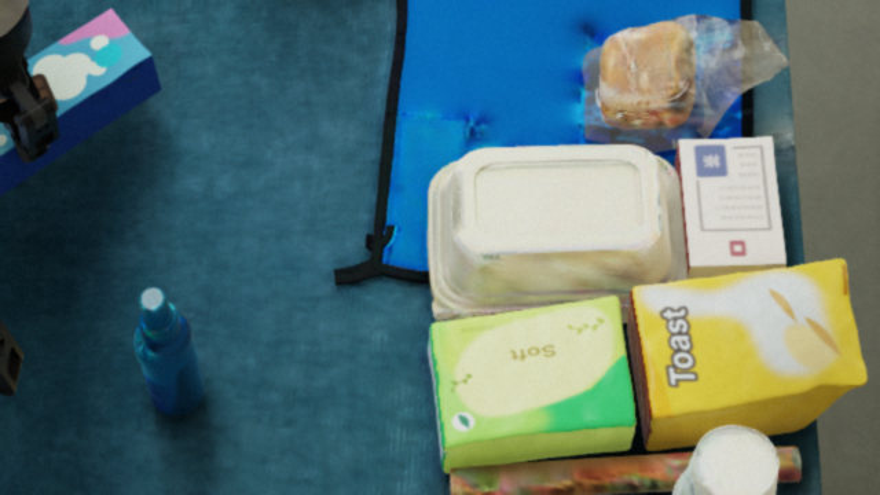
the green tissue pack near (520,387) measured width (cm): 13
depth of the yellow snack box near (717,344) (cm): 156
